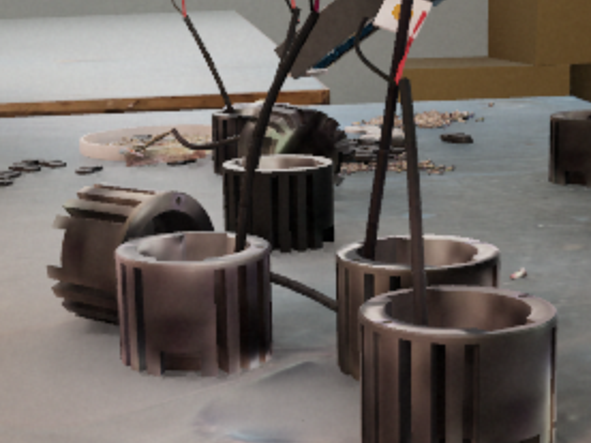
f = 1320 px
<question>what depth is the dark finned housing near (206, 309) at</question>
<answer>about 40.9 centimetres</answer>
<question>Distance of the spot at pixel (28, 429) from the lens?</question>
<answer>about 37.1 centimetres</answer>
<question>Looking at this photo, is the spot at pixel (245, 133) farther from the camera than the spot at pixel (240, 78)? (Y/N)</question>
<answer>N</answer>
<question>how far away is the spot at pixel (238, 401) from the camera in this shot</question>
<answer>about 39.2 centimetres</answer>
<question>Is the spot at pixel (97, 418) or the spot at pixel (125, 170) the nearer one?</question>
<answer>the spot at pixel (97, 418)</answer>
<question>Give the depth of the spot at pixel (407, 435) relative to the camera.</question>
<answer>about 33.7 centimetres</answer>
